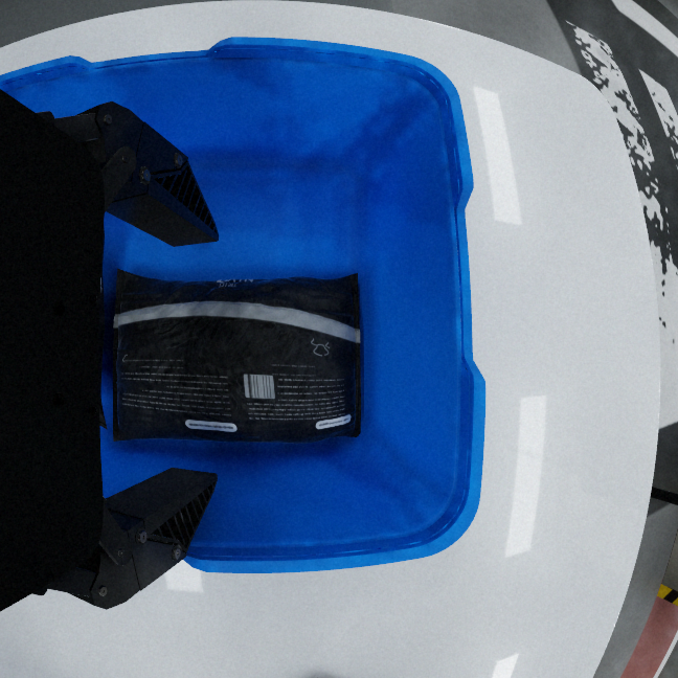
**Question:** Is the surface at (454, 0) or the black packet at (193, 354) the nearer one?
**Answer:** The black packet at (193, 354) sits closer.

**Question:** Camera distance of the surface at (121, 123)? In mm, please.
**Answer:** About 80 mm.

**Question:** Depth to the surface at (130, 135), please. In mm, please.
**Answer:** The depth is 85 mm.

